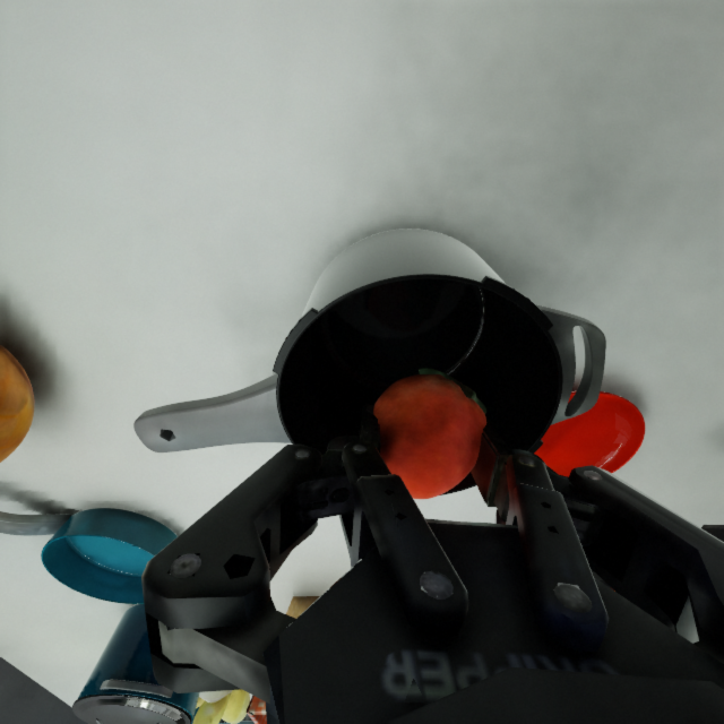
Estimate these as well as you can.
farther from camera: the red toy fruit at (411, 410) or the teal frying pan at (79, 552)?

The teal frying pan

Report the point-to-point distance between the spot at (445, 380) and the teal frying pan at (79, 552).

408 mm

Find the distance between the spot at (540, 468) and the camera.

117 mm

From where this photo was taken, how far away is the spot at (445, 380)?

152 mm

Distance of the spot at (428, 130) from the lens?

166 mm

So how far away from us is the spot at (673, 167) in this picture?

172 mm

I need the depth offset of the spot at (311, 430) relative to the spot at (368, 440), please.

49 mm

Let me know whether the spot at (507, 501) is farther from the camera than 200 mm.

No

